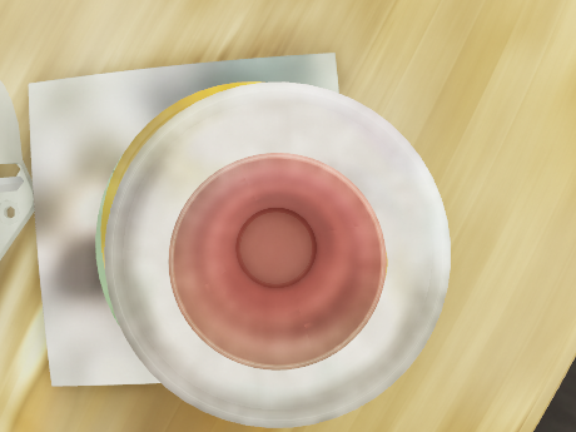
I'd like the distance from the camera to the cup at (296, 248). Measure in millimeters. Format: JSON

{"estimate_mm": 379}

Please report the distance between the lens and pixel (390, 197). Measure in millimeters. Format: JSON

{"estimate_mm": 344}

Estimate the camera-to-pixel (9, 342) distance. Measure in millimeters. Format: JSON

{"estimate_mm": 406}

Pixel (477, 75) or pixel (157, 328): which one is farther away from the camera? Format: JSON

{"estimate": "pixel (477, 75)"}

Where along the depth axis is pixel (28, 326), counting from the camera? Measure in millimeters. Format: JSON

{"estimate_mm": 407}

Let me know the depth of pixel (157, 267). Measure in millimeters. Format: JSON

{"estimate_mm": 345}

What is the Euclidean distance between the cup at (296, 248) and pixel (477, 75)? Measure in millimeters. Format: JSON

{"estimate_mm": 172}

